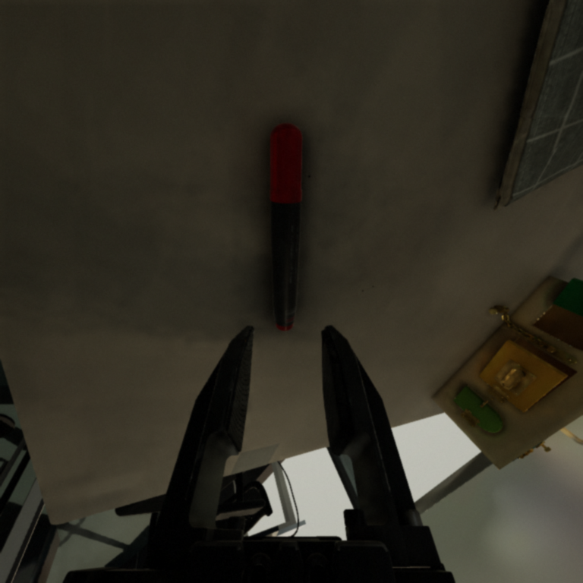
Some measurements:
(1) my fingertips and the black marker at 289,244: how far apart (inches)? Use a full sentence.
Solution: Distance from the claw tips to the black marker at 289,244 is estimated at 2.0 inches.
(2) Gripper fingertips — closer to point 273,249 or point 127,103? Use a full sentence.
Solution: Of the two candidates, point 273,249 and point 127,103, the one nearest the TCP is point 273,249.
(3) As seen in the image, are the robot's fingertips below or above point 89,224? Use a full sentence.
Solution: In the image, the robot's fingertips are below point 89,224.
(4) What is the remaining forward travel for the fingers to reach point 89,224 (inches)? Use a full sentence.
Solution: The approach-axis offset between the TCP and point 89,224 is 1.1 inches.
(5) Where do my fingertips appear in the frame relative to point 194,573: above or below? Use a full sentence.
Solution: The fingertips appear above point 194,573 in the frame.
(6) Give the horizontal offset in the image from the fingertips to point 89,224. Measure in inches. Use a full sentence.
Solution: The horizontal offset in the image from the tool tip to point 89,224 is 3.8 inches to the left.
